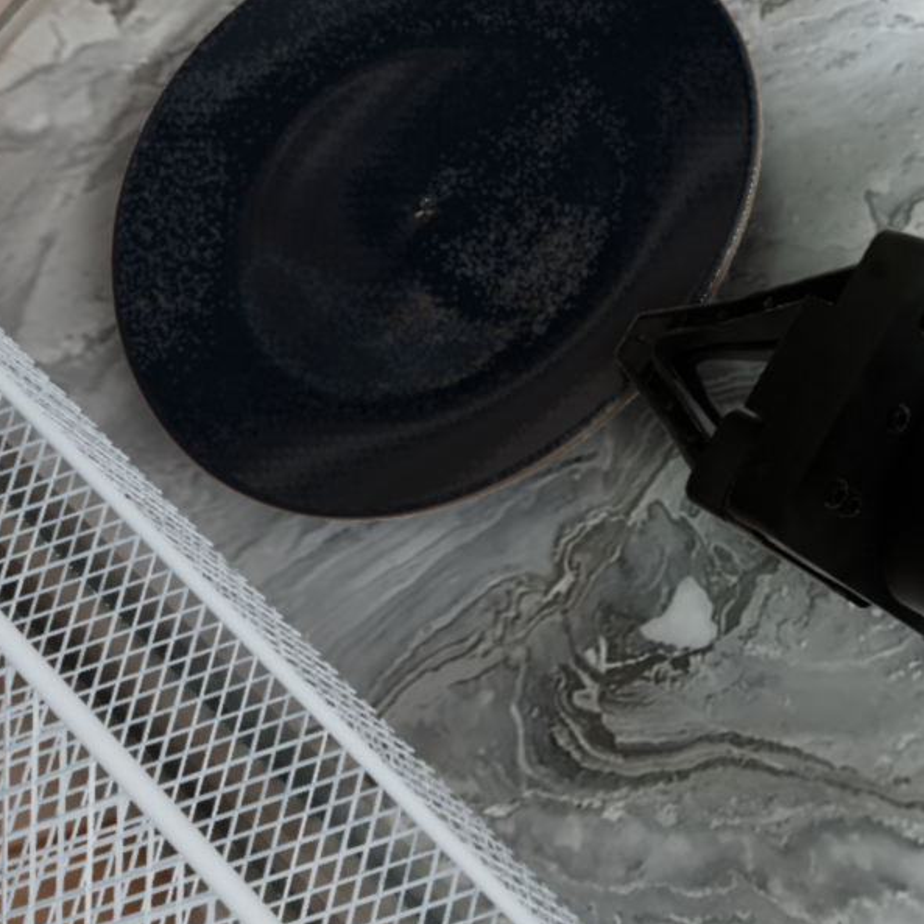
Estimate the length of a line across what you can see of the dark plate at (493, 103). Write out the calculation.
Actual size ≈ 20.1 cm
Edge pixels: (143, 399), (728, 9)
Size in the image = sqrt((728 - 143)^2 + (399 - 9)^2) = 703 px
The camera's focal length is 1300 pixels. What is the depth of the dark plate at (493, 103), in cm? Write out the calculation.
Depth = focal length * actual size / size in the image = 1300 * 20.1 / 703 = 37.2 cm
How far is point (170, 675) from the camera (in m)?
0.411
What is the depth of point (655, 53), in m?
0.361
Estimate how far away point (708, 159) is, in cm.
34.9
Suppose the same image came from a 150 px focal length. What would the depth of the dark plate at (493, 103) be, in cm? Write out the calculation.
Depth = focal length * actual size / size in the image = 150 * 20.1 / 703 = 4.3 cm
